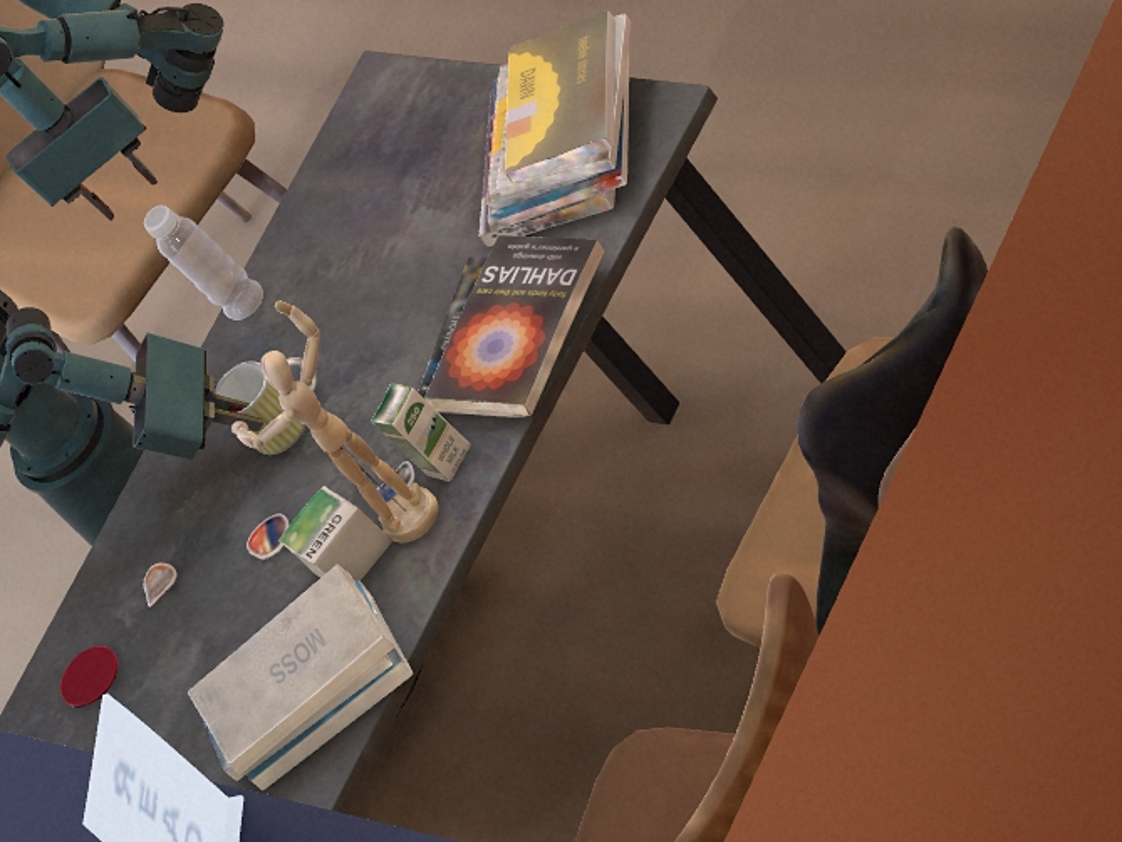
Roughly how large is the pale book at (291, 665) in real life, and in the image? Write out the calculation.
Physical size ≈ 23.5 cm
Opposite edges: (211, 732), (368, 603)
Size in the image = √((368 − 211)² + (732 − 603)²) = 203 px
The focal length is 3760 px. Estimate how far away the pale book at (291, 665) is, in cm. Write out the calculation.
Distance from the camera = focal length × physical size ÷ size in the image = 3760 × 23.5 ÷ 203 = 435.3 cm
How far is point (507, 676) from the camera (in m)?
5.282
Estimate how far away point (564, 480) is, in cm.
543.1
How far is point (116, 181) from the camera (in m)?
5.633
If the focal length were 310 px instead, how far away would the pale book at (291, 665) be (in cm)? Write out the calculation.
Distance from the camera = focal length × physical size ÷ size in the image = 310 × 23.5 ÷ 203 = 35.9 cm
